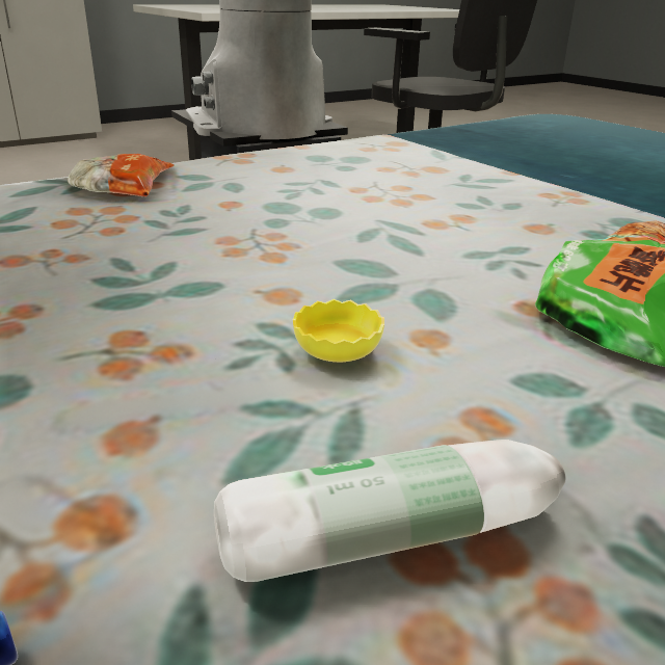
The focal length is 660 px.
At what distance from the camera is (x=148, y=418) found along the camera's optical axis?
297 mm

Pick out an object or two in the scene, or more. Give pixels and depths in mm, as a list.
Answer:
- white bottle [389, 505]: 214 mm
- yellow plastic half eggshell [356, 323]: 363 mm

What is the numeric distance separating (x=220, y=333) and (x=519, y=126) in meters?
0.71

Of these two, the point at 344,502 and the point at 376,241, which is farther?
the point at 376,241

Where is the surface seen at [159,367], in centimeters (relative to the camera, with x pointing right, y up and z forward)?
(-8.8, -1.8, 33.5)

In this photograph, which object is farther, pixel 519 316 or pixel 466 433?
pixel 519 316

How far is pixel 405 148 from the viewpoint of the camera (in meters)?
0.79

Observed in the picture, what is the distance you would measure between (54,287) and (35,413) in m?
0.14

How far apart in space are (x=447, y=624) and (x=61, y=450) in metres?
0.17

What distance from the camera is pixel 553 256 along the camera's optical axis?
484 millimetres

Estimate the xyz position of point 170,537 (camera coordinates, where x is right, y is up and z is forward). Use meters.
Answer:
(-0.057, -0.073, 0.234)

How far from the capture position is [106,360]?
0.34 metres

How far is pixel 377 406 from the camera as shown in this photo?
1.012 ft

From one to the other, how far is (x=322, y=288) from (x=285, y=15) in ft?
1.56

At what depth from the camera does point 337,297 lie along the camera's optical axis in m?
0.41

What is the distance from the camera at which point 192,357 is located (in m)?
0.34

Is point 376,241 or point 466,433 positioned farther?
point 376,241

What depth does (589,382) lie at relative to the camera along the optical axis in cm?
33.1
